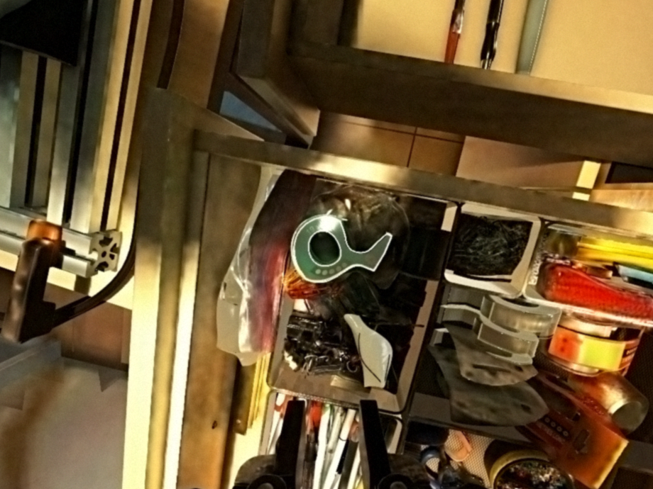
> How far is the plastic bag at 272,239 from the end of the gripper fingers?
~7.8 in
> What's the sideways correction so the jaws line up with the red stapler at 578,285?
right: 8.9 in
> in gripper-cam coordinates, is the dark cylinder at 422,254 an up move or a down move?
up
> What forward distance along the approach axis separates the fingertips from the dark cylinder at 422,254?
~6.9 in
> Is the spot at pixel 203,125 higher or lower than the gripper's aim point in the wrist camera, and by what distance?
up: 5.4 in
> My fingers vs the dark cylinder at 422,254: how far apart, left to right?
right: 3.3 in
